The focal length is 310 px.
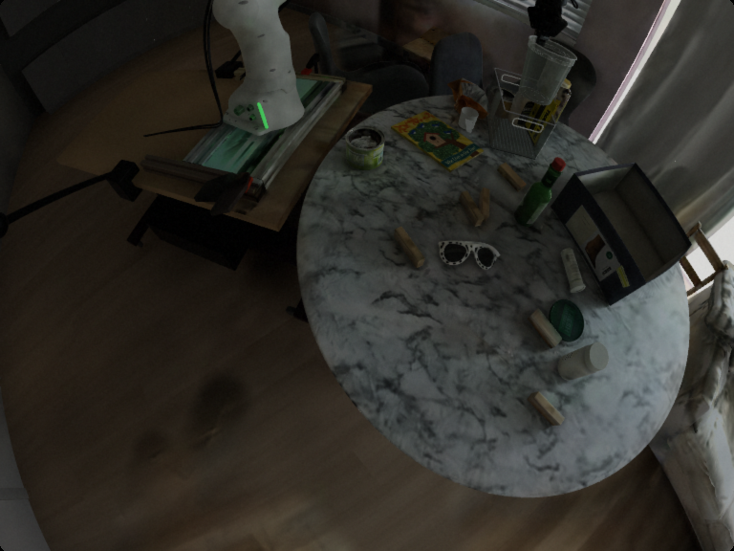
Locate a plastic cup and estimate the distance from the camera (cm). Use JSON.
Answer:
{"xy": [543, 72], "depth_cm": 48.4}

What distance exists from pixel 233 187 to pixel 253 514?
1163mm

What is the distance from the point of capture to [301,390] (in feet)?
3.773

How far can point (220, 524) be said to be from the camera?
34.55 inches

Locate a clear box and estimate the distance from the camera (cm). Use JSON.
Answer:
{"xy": [512, 141], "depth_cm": 67.2}

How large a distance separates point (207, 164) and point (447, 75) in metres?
0.968

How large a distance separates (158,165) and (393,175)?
1.979 ft

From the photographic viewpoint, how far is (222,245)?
113.6 cm

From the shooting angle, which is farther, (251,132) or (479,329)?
(251,132)

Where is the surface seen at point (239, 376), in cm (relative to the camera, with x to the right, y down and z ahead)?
(-51.8, 41.0, 116.1)

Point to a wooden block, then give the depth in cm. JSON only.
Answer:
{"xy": [416, 256], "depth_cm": 53.6}

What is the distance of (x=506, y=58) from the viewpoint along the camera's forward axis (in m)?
1.594

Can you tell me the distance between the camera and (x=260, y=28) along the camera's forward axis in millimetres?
437

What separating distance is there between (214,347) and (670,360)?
5.086 feet

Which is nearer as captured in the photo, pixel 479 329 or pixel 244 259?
pixel 479 329

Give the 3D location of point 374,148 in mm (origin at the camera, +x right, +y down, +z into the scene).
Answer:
(15, -257, 603)

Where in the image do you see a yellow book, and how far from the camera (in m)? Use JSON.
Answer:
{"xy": [460, 146], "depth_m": 0.695}

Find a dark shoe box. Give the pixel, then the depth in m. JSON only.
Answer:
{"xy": [622, 224], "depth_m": 0.629}

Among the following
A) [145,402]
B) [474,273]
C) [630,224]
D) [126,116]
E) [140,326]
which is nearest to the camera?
[474,273]

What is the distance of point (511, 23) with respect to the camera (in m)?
1.371

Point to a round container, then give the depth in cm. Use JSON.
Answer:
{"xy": [375, 155], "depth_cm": 62.4}

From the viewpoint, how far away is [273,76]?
571 mm

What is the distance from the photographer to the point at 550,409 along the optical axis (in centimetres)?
42.1
